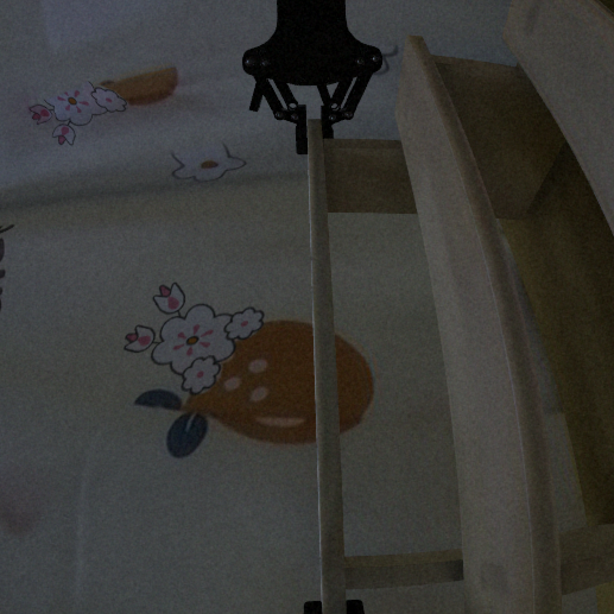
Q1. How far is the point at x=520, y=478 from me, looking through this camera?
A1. 106 mm

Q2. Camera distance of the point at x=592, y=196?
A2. 230 mm

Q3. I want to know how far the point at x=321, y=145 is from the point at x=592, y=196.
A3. 179 mm

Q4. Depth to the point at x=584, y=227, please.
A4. 241 mm

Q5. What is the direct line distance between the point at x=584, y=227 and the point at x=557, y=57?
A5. 125 mm

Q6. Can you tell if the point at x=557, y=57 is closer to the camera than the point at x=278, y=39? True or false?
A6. true

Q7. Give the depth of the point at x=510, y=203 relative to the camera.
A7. 298 mm

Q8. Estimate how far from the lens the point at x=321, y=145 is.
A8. 260 mm

